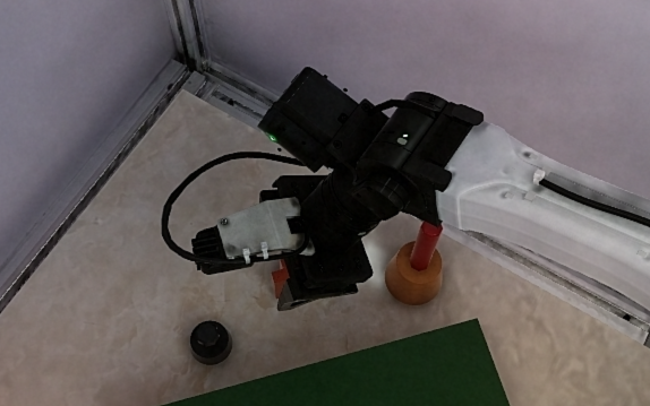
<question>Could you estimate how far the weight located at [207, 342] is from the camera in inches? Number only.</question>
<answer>33.4</answer>
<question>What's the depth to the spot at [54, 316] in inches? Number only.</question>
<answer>35.5</answer>
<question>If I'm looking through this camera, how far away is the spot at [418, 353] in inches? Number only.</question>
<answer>31.5</answer>
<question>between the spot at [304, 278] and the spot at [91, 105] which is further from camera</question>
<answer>spot at [91, 105]</answer>
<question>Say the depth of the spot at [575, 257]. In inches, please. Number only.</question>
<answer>20.7</answer>
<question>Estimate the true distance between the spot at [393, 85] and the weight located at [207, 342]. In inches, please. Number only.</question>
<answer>13.4</answer>
